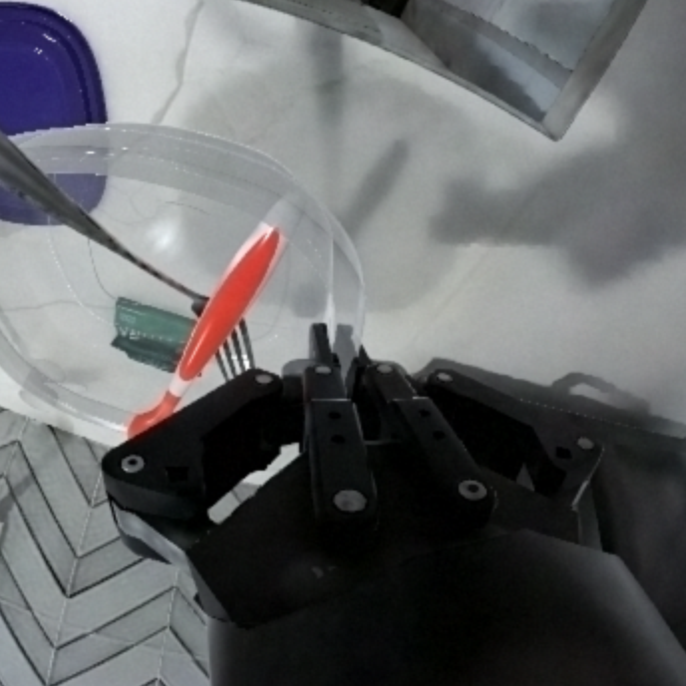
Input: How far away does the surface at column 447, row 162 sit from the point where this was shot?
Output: Roughly 239 millimeters from the viewpoint.
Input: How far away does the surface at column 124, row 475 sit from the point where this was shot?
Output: Roughly 76 millimeters from the viewpoint.
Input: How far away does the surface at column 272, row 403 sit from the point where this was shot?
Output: Roughly 115 millimeters from the viewpoint.
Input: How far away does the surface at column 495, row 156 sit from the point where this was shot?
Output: Roughly 235 millimeters from the viewpoint.
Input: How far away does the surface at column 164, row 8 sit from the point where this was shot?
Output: Roughly 159 millimeters from the viewpoint.
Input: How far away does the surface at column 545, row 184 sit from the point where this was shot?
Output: Roughly 248 millimeters from the viewpoint.
